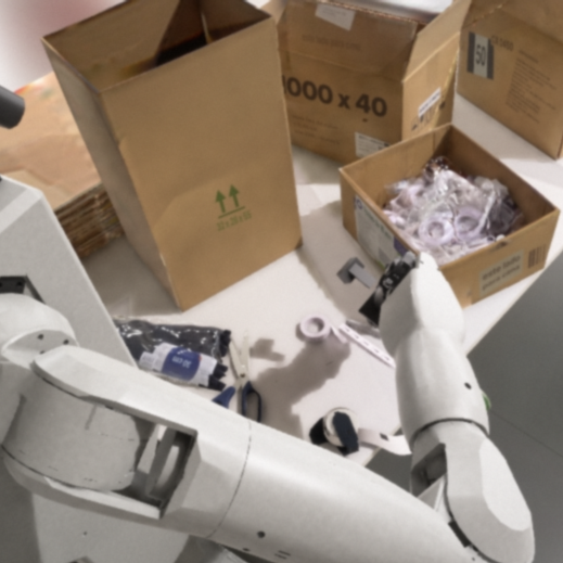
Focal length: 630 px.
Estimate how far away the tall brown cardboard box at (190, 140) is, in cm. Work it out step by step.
Actual size ≈ 42.4 cm
Opposite edges: (100, 179), (285, 100)
Size in the image = √((285 − 100)² + (179 − 100)²) = 201 px
Depth = focal length × actual size / size in the image = 630 × 42.4 / 201 = 132.9 cm
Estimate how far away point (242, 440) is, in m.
0.55
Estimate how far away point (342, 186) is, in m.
1.38
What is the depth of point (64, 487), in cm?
50.4
